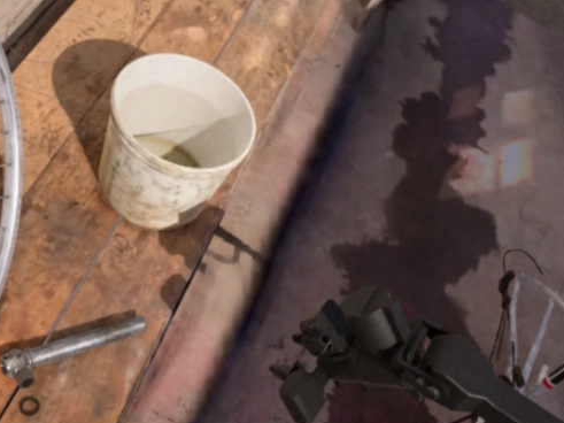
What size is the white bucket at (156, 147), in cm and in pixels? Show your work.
True span ≈ 28.3 cm
Edge pixels: (164, 229), (192, 57)
Apparent span = √((192 - 164)² + (229 - 57)²) = 174 px
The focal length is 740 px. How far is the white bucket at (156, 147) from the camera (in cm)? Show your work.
Distance from the camera = focal length × true span / apparent span = 740 × 28.3 / 174 = 120.4 cm
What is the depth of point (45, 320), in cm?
109.3
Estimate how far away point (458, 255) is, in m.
2.847
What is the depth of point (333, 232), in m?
2.662
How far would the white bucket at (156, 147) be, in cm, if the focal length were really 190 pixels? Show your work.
Distance from the camera = focal length × true span / apparent span = 190 × 28.3 / 174 = 30.9 cm
